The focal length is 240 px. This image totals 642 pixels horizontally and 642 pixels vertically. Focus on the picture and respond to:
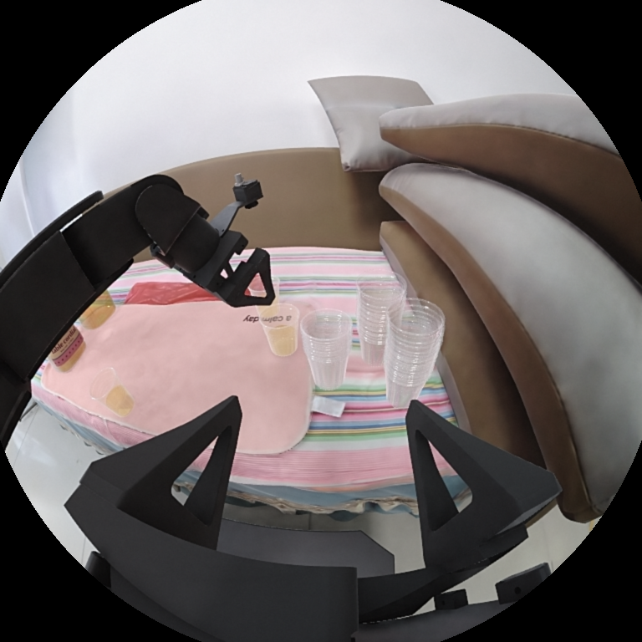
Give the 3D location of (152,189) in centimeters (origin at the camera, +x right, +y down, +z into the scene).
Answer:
(-13.3, -10.4, 13.2)

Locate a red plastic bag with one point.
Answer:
(155, 297)

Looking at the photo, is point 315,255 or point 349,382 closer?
point 349,382

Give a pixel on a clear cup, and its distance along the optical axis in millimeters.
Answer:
[112, 389], 253 millimeters

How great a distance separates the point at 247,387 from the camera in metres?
0.345

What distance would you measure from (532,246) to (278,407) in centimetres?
35.5

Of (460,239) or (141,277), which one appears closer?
(460,239)

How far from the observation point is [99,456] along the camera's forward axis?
0.531 meters

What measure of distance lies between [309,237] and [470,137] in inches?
25.03

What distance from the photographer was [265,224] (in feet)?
2.518

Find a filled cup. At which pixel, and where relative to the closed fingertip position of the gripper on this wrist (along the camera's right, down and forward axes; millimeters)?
(282, 332), offset (-61, -25, 251)

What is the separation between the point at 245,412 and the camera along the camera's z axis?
12.28 inches

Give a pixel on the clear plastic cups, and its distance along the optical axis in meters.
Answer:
[314,338], 0.276 meters

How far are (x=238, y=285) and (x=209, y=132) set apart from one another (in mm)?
1041

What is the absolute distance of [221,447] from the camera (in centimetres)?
8.8

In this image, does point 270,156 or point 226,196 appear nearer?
point 270,156

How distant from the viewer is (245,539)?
0.290 metres

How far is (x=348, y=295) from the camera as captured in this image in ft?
1.754

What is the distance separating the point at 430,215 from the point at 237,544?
66.3 centimetres

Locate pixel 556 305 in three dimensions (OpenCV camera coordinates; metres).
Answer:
(0.172, -0.011, 0.111)

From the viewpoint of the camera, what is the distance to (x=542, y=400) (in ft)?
0.352
